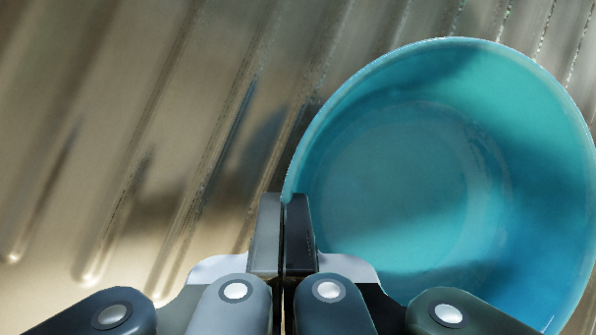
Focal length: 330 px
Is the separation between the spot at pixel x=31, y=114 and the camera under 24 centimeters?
yes
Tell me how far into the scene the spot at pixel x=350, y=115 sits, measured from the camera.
12.8 centimeters
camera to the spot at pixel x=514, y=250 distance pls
14.2 centimeters
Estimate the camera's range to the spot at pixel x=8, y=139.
12.2 centimeters
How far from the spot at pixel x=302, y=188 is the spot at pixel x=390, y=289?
6.0 centimeters
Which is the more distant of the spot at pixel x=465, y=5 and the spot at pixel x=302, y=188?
the spot at pixel x=465, y=5
